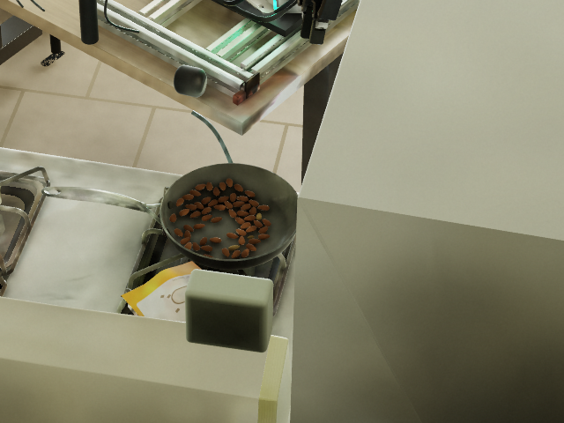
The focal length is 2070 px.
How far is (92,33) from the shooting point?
3.687m

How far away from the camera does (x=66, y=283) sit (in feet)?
9.870

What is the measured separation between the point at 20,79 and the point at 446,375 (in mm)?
2538

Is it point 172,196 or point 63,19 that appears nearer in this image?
point 172,196

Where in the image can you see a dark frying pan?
[271,185]

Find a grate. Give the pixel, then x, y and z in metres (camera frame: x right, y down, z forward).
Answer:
(144,243), at (-0.204, 0.048, 3.059)

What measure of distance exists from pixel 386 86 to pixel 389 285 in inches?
9.48

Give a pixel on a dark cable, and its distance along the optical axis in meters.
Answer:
(195, 114), 3.873 meters

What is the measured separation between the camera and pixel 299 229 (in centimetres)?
229.3

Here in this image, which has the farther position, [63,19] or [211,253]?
[63,19]

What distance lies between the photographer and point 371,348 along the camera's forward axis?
239.7 centimetres

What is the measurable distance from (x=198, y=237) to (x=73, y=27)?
0.852 metres

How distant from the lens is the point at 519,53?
8.042 feet

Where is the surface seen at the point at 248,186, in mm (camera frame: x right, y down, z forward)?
(-51, -37, 3086)

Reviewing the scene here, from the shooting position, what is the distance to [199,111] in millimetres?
3615

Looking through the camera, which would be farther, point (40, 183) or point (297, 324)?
point (40, 183)

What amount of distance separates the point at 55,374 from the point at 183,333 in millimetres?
168

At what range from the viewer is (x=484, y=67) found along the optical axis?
2.431m

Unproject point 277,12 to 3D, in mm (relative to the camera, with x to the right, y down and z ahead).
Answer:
(-9, -351, 3655)

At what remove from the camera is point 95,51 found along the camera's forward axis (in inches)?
146.24
